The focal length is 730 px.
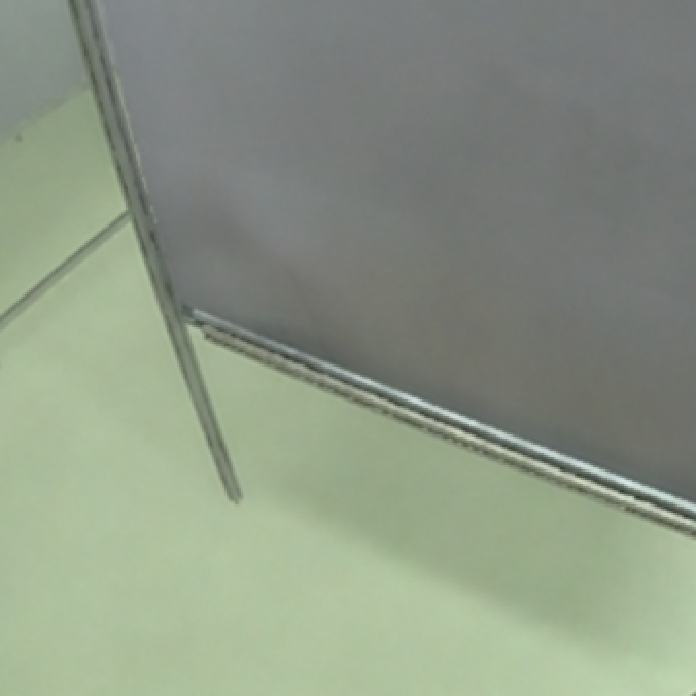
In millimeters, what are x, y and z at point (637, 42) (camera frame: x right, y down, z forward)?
(272, -280, 597)

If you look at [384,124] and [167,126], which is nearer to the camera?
[384,124]

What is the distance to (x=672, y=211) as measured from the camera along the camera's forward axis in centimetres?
69.8

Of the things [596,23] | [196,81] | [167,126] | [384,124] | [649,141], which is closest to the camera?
[596,23]

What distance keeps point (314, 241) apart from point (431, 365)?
0.253m

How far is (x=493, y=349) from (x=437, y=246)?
0.174m

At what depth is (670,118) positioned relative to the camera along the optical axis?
63.1 centimetres

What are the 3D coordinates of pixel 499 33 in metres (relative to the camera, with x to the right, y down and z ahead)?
(0.153, -0.311, 0.666)

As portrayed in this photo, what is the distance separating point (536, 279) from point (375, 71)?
0.314m

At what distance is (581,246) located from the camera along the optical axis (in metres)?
0.792

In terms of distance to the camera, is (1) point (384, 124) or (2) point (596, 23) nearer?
(2) point (596, 23)

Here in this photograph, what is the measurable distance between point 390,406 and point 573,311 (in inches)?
15.37

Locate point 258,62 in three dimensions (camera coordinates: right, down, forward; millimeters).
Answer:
(-111, -355, 851)

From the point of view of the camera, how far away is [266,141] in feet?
3.078

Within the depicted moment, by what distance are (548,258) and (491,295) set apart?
0.111m

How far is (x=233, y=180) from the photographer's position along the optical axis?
1.026 m

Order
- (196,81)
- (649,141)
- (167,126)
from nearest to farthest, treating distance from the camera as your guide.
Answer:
(649,141)
(196,81)
(167,126)

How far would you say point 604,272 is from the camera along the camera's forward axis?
0.800 metres

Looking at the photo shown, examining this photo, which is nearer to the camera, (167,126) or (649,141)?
(649,141)

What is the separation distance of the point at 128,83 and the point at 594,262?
708 millimetres

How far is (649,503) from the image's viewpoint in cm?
101.3

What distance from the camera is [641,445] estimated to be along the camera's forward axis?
0.957 m

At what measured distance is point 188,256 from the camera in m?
1.222
